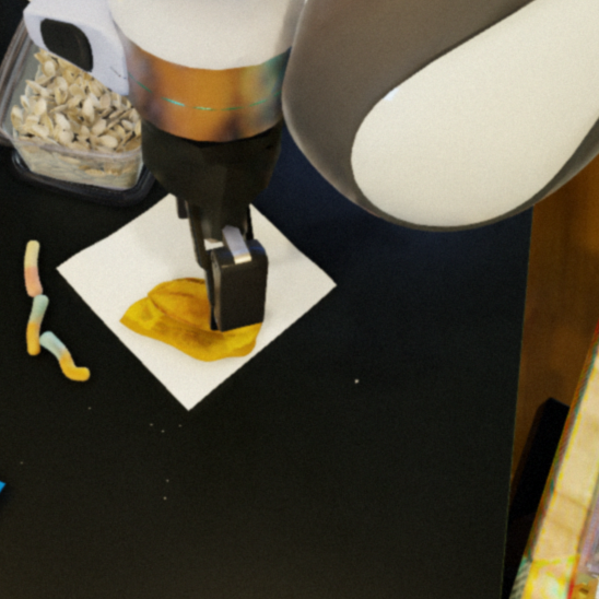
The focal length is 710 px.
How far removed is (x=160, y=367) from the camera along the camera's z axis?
554 mm

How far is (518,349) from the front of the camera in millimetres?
607

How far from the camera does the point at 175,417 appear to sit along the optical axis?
1.771ft

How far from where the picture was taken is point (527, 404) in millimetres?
1408

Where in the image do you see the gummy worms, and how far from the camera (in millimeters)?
(32, 271), 572 millimeters

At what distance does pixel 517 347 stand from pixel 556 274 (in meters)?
1.033

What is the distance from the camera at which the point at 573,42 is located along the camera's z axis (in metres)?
0.179

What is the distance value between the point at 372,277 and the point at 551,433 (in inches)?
30.78

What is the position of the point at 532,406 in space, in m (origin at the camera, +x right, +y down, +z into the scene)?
(0.457, 0.209, 1.408)

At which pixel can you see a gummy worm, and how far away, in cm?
[62, 355], 54.2 cm

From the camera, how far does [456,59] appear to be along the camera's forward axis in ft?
0.603

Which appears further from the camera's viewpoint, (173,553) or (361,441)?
(361,441)

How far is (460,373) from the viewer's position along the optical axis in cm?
58.9

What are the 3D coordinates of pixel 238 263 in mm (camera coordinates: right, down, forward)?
(-32, -19, 375)

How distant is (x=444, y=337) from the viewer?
1.981 feet

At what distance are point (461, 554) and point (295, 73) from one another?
0.415 metres

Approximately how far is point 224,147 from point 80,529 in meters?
0.301

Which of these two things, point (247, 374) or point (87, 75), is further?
point (87, 75)
